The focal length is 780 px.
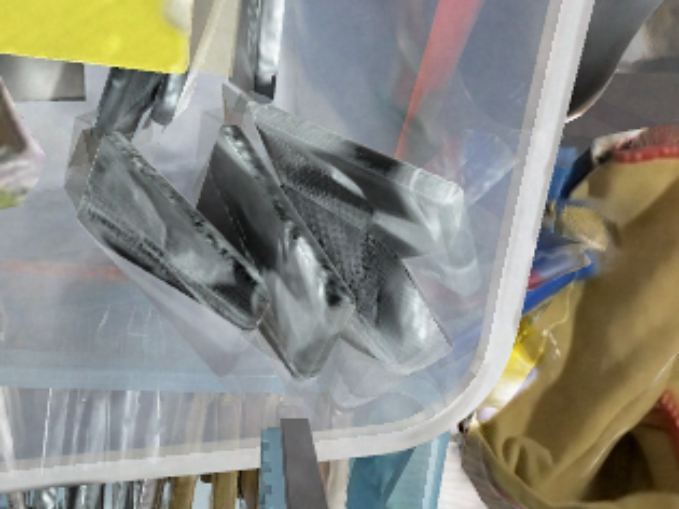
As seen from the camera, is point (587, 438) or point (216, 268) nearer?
point (216, 268)

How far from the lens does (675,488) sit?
0.352 meters

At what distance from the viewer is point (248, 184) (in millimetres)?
195

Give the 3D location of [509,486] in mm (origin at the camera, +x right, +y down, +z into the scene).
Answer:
(78, 108, 373)

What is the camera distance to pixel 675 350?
12.77 inches

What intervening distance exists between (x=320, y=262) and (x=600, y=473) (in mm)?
250

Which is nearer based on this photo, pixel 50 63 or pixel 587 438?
pixel 50 63

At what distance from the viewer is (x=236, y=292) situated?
0.193 metres

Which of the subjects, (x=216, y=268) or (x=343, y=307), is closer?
(x=343, y=307)

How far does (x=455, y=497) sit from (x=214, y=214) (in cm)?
25.0

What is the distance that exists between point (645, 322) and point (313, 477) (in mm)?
244

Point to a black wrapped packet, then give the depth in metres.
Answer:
(309, 255), 0.178 metres

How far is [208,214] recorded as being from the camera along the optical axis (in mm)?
215

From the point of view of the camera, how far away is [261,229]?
0.191 m

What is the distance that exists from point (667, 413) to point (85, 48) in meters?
0.284

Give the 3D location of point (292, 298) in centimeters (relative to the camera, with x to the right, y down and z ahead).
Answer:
(-1.1, 1.0, 18.2)

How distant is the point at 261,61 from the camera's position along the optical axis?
0.724 ft

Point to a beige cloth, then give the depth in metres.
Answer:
[593,372], 0.342 metres

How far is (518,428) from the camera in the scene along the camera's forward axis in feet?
1.203
